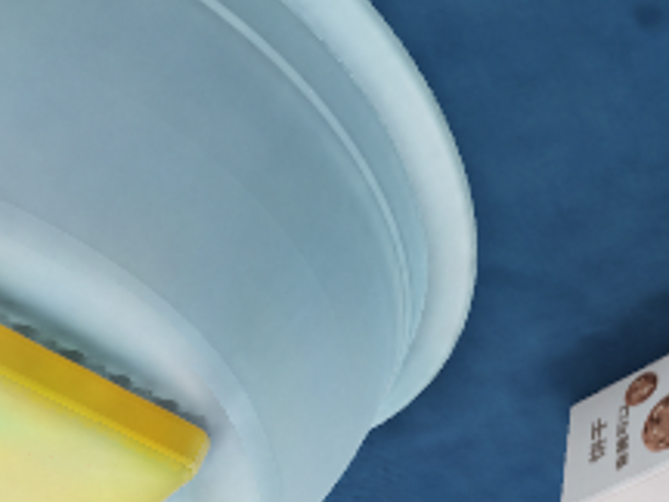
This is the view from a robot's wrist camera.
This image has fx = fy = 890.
quick q: point (636, 484) under 10 cm from the cam?
(a) Yes (b) No
b
what is distance of the yellow sponge block at (41, 453) to the camera
(a) 20 cm (b) 32 cm
a
From where this photo was taken, how far away is point (168, 367)?
(a) 35 cm (b) 20 cm
b
Let me know the depth of point (202, 367).
(a) 37 cm (b) 67 cm (c) 20 cm
c
